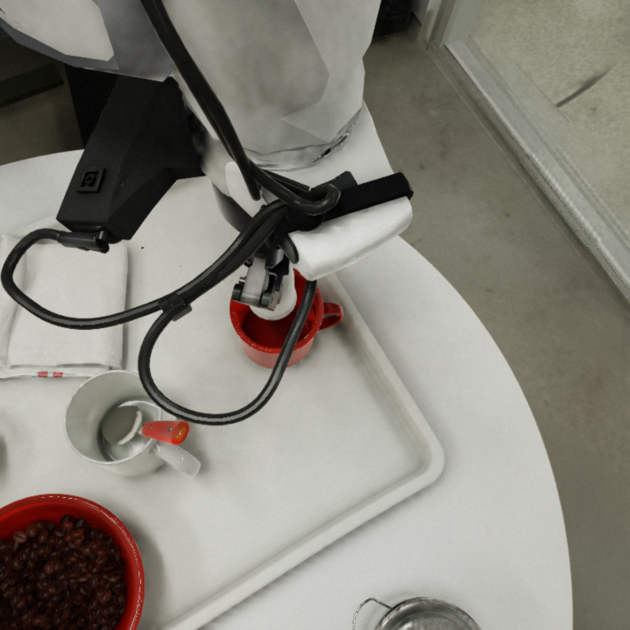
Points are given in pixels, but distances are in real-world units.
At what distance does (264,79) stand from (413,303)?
1.538ft

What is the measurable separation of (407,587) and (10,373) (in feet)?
1.470

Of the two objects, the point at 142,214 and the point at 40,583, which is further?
the point at 40,583

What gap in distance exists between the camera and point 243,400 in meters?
0.594

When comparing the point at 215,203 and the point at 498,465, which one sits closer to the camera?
the point at 498,465

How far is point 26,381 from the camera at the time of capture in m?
0.585

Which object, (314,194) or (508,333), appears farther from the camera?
(508,333)

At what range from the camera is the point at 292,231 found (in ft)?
0.865

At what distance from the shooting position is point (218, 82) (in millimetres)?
226

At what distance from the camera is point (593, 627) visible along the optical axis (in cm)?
122.1

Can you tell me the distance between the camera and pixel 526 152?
1633 mm

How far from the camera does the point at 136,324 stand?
0.616m

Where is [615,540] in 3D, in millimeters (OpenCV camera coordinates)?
(686, 516, 1291)

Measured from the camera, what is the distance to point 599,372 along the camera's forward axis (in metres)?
1.440

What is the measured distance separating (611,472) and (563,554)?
2.992 ft

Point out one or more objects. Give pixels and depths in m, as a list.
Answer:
- steel pot (397, 611): 0.456 m
- red handled utensil (121, 424): 0.556 m

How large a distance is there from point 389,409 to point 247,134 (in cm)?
41.0

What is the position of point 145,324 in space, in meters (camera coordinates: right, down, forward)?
(-0.185, 0.010, 0.616)
